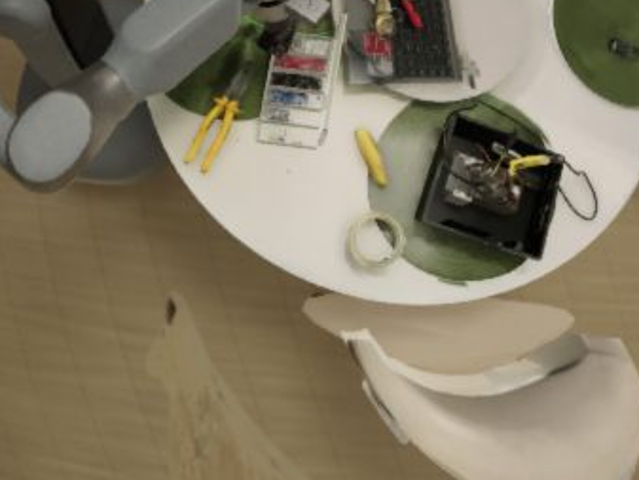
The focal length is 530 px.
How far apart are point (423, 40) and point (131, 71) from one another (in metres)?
0.589

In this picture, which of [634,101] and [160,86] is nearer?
[160,86]

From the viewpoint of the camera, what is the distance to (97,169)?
4.751 ft

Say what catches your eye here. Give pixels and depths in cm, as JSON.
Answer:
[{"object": "black plastic box", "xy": [526, 228], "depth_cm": 96.2}, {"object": "clear compartment box", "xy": [306, 133], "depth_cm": 96.4}]

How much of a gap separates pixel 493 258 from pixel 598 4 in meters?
0.645

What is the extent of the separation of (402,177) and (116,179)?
93.1cm

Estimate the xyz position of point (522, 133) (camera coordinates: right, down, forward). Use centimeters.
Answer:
(39.4, -21.1, 97.9)

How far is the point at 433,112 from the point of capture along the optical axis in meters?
0.975

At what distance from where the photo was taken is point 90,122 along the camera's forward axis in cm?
51.7

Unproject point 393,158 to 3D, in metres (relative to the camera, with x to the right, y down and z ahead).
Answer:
(0.134, -0.150, 0.967)

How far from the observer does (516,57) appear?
962mm

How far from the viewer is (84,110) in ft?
1.683

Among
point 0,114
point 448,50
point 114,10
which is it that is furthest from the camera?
point 114,10

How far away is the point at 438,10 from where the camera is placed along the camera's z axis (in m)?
0.946

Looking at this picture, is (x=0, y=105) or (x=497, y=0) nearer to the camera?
(x=0, y=105)

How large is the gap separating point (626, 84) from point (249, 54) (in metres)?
0.805

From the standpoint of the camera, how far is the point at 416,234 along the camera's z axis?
960mm

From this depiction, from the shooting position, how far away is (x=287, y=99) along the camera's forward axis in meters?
0.956
